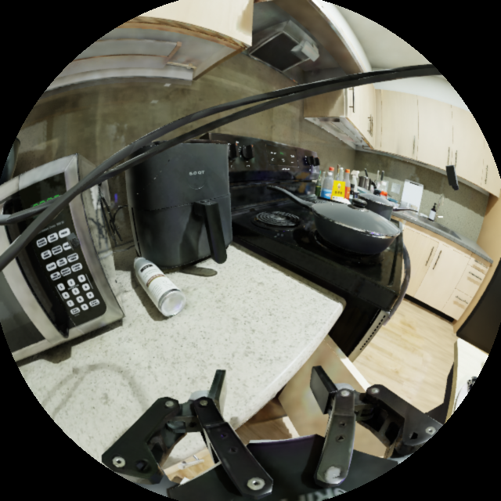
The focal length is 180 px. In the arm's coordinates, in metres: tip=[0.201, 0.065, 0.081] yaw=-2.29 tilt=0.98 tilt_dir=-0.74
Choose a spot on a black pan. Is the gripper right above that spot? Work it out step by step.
Black pan: pixel (364, 246)
Going straight down, the gripper lands at: (259, 402)
Error right in the image ≈ 0.242 m
Error up in the image ≈ 0.252 m
Image right, in the arm's axes = (cos(yaw), sin(yaw)) = (cos(-2.29), sin(-2.29)) = (-0.659, -0.752)
Image up, in the arm's axes = (-sin(yaw), cos(yaw)) = (0.752, -0.659)
Move = error right × image right + error up × image up = 0.242 × (-0.659, -0.752) + 0.252 × (0.752, -0.659) = (0.030, -0.348) m
New position = tip + move = (0.201, 0.065) + (0.030, -0.348) = (0.231, -0.283) m
Distance to move = √(0.030² + (-0.348)²) = 0.349 m
Lined up (within 0.02 m)? 0.349 ≥ 0.02, so no
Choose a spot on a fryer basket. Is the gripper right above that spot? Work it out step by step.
Fryer basket: pixel (201, 233)
Going straight down, the gripper lands at: (259, 402)
Error right in the image ≈ -0.126 m
Error up in the image ≈ 0.316 m
Image right, in the arm's axes = (cos(yaw), sin(yaw)) = (cos(-2.29), sin(-2.29)) = (-0.659, -0.752)
Image up, in the arm's axes = (-sin(yaw), cos(yaw)) = (0.752, -0.659)
Move = error right × image right + error up × image up = -0.126 × (-0.659, -0.752) + 0.316 × (0.752, -0.659) = (0.321, -0.113) m
New position = tip + move = (0.201, 0.065) + (0.321, -0.113) = (0.522, -0.048) m
Distance to move = √(0.321² + (-0.113)²) = 0.340 m
Lined up (within 0.02 m)? 0.340 ≥ 0.02, so no
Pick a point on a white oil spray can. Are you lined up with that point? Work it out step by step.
White oil spray can: pixel (163, 295)
Going straight down, the gripper lands at: (259, 402)
Error right in the image ≈ -0.153 m
Error up in the image ≈ 0.137 m
Image right, in the arm's axes = (cos(yaw), sin(yaw)) = (cos(-2.29), sin(-2.29)) = (-0.659, -0.752)
Image up, in the arm's axes = (-sin(yaw), cos(yaw)) = (0.752, -0.659)
Move = error right × image right + error up × image up = -0.153 × (-0.659, -0.752) + 0.137 × (0.752, -0.659) = (0.204, 0.025) m
New position = tip + move = (0.201, 0.065) + (0.204, 0.025) = (0.405, 0.090) m
Distance to move = √(0.204² + 0.025²) = 0.206 m
Lined up (within 0.02 m)? 0.206 ≥ 0.02, so no
